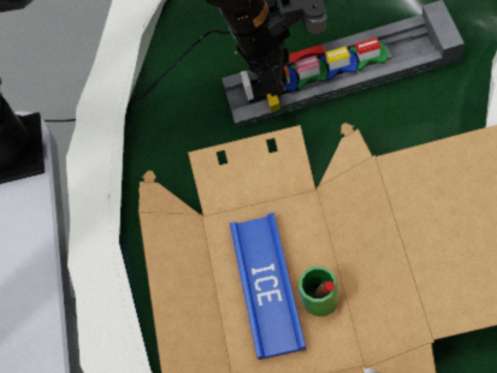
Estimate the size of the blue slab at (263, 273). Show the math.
Actual span ≈ 18.9 cm
Endpoints: (251, 220), (282, 354)
Span in the image = sqrt((282 - 251)^2 + (354 - 220)^2) = 138 px
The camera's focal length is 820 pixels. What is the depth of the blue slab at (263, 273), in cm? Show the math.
Depth = focal length * actual span / span in the image = 820 * 18.9 / 138 = 112.3 cm
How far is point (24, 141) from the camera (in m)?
1.243
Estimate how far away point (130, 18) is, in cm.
128.8
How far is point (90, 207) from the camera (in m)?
1.139
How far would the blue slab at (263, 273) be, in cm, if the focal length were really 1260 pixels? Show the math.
Depth = focal length * actual span / span in the image = 1260 * 18.9 / 138 = 172.6 cm
